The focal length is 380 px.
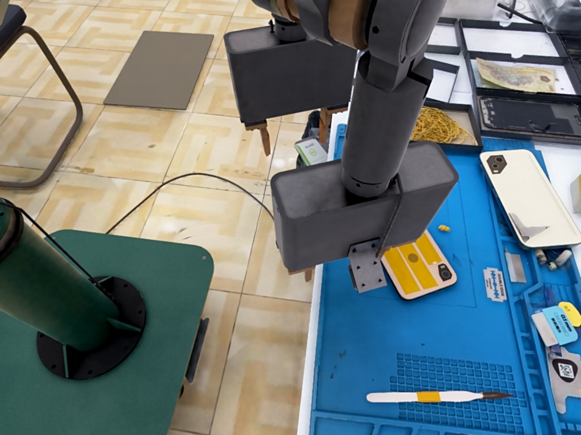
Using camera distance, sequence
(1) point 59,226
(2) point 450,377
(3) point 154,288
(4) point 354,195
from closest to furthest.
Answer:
(4) point 354,195, (2) point 450,377, (3) point 154,288, (1) point 59,226

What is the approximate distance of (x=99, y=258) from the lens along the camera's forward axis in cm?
101.8

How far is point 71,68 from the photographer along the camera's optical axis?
6.197 feet

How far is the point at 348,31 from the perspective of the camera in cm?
18.4

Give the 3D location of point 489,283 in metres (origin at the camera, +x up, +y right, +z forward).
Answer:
(-0.079, 0.237, 0.451)

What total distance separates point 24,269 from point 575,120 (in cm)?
90.3

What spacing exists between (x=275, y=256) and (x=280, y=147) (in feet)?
1.680

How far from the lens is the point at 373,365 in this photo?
403 millimetres

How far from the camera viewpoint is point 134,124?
1665 millimetres

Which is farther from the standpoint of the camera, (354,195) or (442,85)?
(442,85)

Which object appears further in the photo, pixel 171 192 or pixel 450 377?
pixel 171 192

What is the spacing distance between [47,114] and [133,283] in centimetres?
118.0

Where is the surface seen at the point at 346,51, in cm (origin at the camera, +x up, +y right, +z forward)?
(18.0, 6.1, 41.2)

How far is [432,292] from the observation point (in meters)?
0.441

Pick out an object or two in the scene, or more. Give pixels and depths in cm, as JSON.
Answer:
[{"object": "banknote", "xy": [516, 77], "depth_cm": 65.6}, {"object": "cream phone back housing", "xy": [517, 174], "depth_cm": 52.1}, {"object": "dark tray", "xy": [491, 93], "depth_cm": 63.3}, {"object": "grey door mat", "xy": [165, 63], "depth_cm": 189.3}, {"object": "empty tray", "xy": [494, 38], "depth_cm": 73.3}]

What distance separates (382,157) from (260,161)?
1330 mm

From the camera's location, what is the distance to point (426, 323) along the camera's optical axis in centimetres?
42.7

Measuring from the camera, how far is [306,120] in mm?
1674
